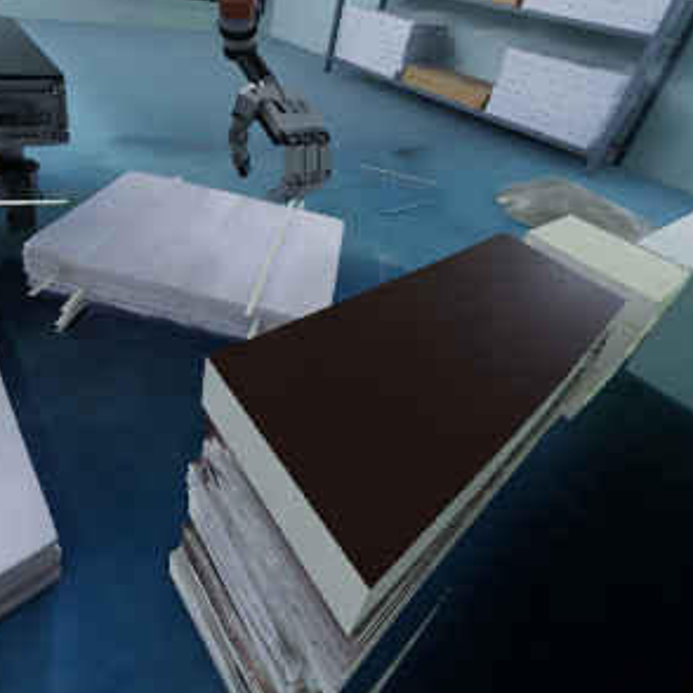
hey which is further back, the spot at (559, 342) or the spot at (460, 156)
Format: JSON

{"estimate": "spot at (460, 156)"}

Could you estimate how far the spot at (38, 573) is from the camera? Measure in millimetres. Format: JSON

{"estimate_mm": 539}

hey which is further back, the spot at (616, 573) or the spot at (460, 675)
Format: JSON

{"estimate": "spot at (616, 573)"}

How far apart, point to point, are the spot at (460, 156) and the spot at (394, 107)? Measure in millimetres. Format: JSON

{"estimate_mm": 731}

I'd like the distance from the camera to the spot at (394, 107). Measure in millimetres. Format: JSON

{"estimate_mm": 2415}

